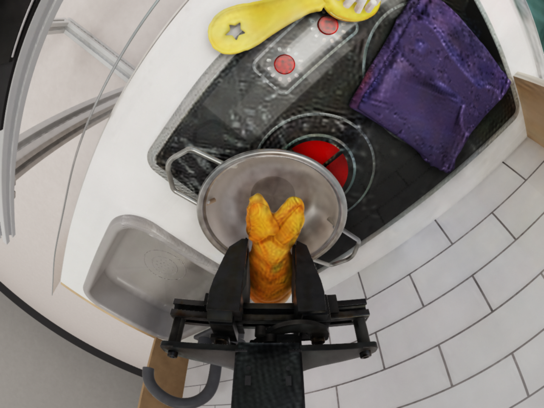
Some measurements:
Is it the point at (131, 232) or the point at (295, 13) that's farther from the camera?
The point at (131, 232).

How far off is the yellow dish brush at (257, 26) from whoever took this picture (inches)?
Roughly 4.4 inches.

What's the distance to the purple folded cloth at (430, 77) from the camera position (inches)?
Roughly 4.7 inches.

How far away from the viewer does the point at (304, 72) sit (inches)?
Roughly 5.2 inches.

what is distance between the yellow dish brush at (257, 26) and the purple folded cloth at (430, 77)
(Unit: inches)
Roughly 4.4 inches.

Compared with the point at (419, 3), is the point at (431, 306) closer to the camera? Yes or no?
No.

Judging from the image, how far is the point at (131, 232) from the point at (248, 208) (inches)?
Roughly 9.0 inches.

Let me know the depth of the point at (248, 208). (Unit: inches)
Roughly 5.2 inches.

